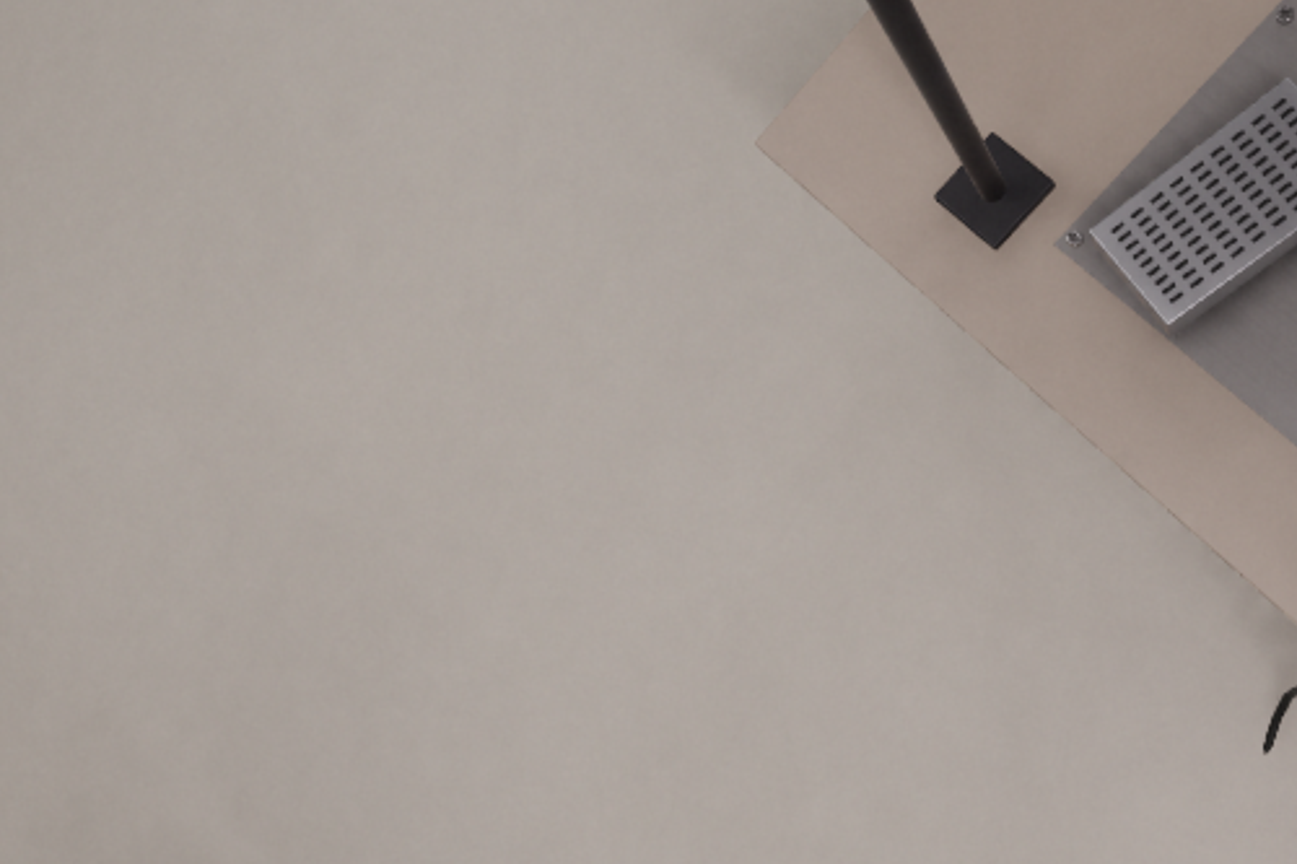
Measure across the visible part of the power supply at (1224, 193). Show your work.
True size ≈ 11.7 cm
Opposite edges: (1191, 150), (1275, 260)
Apparent size = √((1275 - 1191)² + (260 - 150)²) = 138 px
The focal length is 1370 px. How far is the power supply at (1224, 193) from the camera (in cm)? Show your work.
Depth = focal length × true size / apparent size = 1370 × 11.7 / 138 = 116.2 cm
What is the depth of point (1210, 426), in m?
1.20
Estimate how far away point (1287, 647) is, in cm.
175.8
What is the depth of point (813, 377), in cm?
204.0
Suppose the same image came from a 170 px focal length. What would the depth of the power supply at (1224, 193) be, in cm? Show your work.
Depth = focal length × true size / apparent size = 170 × 11.7 / 138 = 14.4 cm
